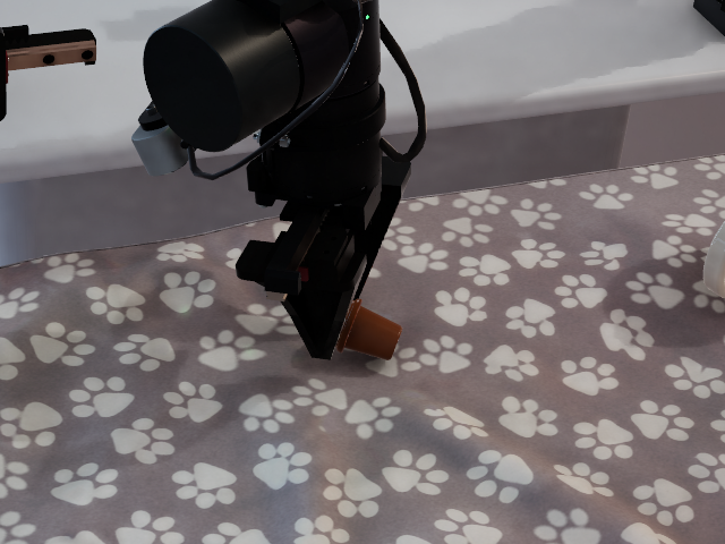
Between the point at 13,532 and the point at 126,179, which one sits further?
the point at 126,179

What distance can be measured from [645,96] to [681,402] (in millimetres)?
315

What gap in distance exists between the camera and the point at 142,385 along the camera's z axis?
90.6cm

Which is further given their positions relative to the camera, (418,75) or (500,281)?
(418,75)

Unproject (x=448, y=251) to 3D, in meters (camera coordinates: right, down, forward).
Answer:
(0.050, -0.012, 1.025)

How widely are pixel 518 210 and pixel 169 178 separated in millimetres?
247

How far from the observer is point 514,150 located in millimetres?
1257

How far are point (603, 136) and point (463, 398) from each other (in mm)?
414

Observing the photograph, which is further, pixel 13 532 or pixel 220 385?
pixel 220 385

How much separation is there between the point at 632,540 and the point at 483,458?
0.09m

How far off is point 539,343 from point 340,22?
0.806 ft

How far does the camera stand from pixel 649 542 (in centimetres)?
82.9

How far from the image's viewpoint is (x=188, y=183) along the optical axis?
1176mm

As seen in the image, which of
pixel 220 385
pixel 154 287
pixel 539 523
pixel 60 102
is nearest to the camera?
pixel 539 523

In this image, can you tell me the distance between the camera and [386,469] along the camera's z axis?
2.856ft

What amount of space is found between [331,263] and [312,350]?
92 millimetres

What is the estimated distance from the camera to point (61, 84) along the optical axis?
1.11 meters

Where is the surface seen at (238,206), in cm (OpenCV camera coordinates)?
(-8.5, -4.5, 120.2)

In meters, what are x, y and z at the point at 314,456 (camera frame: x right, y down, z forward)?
(-0.024, 0.091, 0.863)

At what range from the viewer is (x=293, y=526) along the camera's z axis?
2.715 ft

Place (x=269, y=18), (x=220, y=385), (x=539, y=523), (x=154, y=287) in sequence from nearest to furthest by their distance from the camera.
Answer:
(x=269, y=18)
(x=539, y=523)
(x=220, y=385)
(x=154, y=287)

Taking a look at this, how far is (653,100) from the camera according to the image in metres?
1.19

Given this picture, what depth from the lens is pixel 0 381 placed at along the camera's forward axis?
899mm
